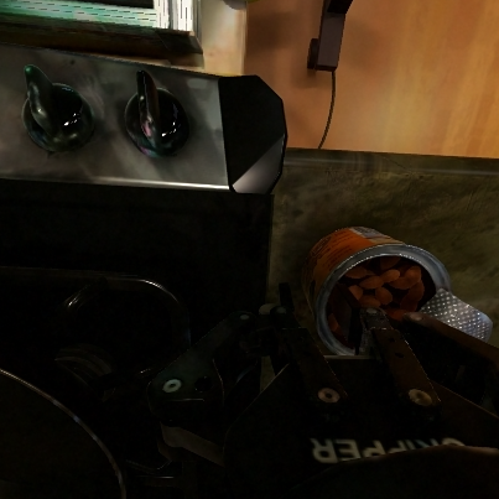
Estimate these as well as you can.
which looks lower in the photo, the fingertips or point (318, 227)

the fingertips

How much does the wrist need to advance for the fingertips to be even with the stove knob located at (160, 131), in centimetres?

4.3 centimetres

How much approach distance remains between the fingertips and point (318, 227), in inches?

1.9 inches

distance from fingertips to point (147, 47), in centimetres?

32.2 centimetres

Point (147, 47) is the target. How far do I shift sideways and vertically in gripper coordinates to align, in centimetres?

left 16.0 centimetres and up 21.0 centimetres

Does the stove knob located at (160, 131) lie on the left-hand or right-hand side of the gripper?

left

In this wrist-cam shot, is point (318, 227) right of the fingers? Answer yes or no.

yes

